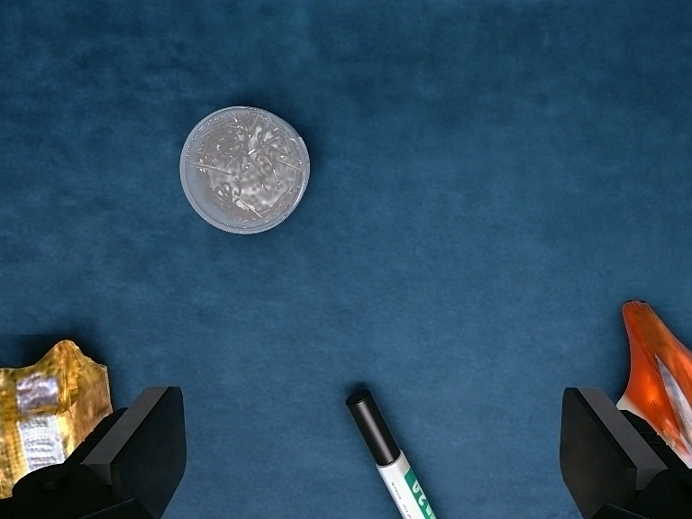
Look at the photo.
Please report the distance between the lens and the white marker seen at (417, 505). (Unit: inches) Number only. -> 13.7
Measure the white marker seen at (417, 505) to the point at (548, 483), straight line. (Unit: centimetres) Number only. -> 7.5
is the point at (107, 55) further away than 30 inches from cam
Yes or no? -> no
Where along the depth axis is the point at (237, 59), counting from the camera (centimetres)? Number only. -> 32.3
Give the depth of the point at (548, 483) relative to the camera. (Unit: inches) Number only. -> 14.2
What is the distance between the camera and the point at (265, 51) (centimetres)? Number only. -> 32.1
